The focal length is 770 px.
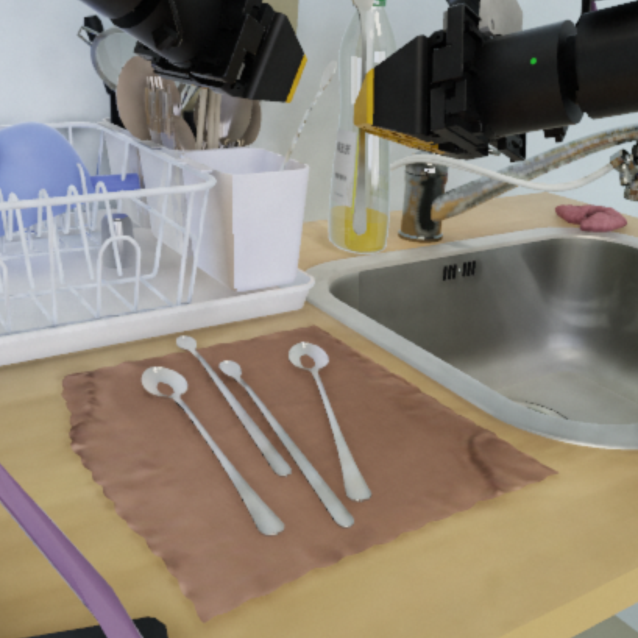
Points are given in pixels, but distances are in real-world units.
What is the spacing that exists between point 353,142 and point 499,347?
30.3 centimetres

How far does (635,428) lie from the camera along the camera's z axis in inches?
19.04

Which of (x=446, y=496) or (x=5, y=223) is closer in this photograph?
(x=446, y=496)

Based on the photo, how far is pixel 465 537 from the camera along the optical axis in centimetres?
37.7

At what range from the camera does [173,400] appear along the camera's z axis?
48.8cm

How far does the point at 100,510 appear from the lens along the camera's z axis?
387 millimetres

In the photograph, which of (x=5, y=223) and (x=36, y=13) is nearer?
(x=5, y=223)

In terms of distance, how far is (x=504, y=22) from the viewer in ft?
1.57

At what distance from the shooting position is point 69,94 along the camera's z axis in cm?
79.1

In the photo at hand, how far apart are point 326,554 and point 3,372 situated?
286 millimetres

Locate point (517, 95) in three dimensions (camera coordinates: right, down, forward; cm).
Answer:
(11.2, -12.4, 44.6)

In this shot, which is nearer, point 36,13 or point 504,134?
point 504,134

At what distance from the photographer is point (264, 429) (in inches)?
18.33

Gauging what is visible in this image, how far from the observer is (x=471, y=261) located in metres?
0.84

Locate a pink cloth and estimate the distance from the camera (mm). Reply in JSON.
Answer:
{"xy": [591, 222], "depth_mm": 914}

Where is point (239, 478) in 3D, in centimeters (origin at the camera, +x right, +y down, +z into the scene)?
(-4.3, 8.6, 41.0)

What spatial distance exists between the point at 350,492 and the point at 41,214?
1.309 ft

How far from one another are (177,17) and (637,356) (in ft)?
2.13
